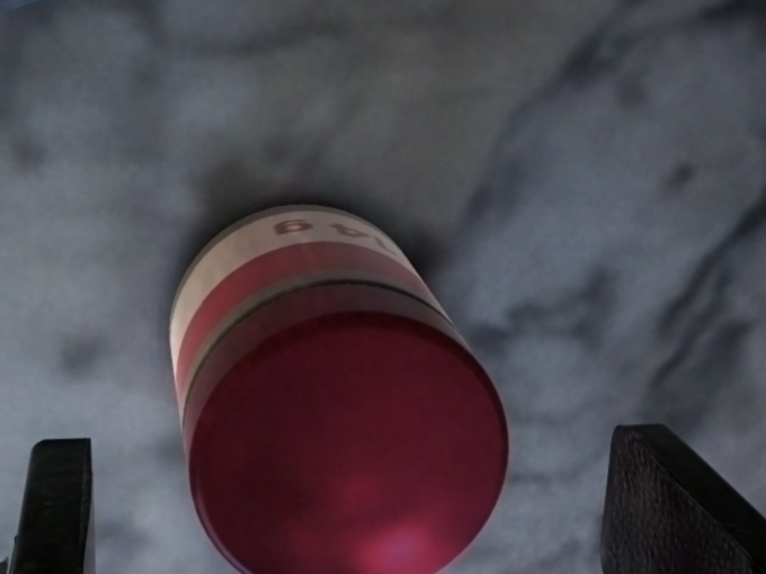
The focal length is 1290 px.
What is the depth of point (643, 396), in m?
0.235
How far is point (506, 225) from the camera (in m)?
0.221
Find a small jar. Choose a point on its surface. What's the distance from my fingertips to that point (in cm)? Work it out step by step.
Where the fingertips would meet: at (342, 476), depth: about 16.9 cm
Small jar: at (381, 477), depth: about 17.2 cm
Forward = object depth - fingertip depth = 17.2 - 16.9 = 0.3 cm
Right of the fingertips: about 0.5 cm
Down from the fingertips: about 0.1 cm
Total distance = sqrt(forward^2 + right^2 + down^2) = sqrt(0.3^2 + 0.5^2 + 0.1^2) = 0.6 cm
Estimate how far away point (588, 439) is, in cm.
23.7
